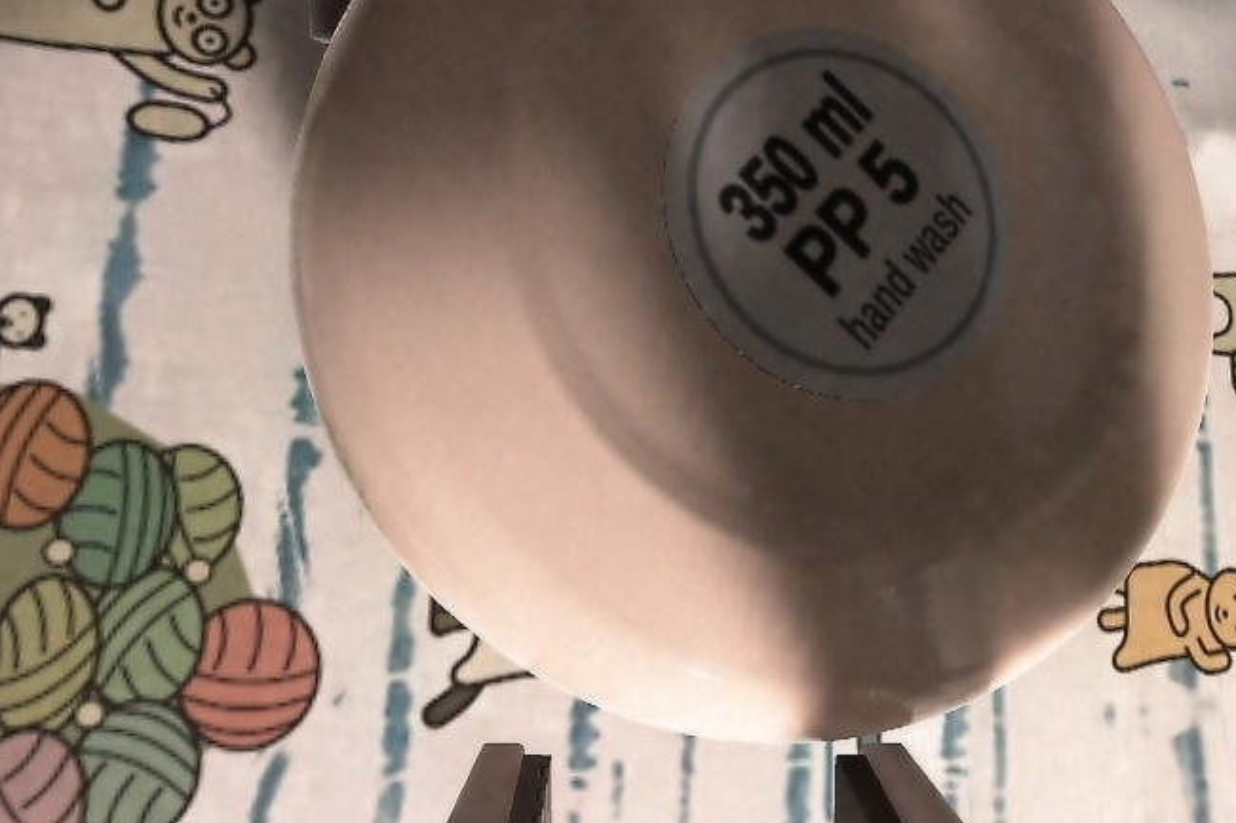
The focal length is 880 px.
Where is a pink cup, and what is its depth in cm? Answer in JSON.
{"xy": [771, 426], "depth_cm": 6.4}
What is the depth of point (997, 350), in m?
0.070
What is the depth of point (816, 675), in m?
0.062
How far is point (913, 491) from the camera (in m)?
0.066
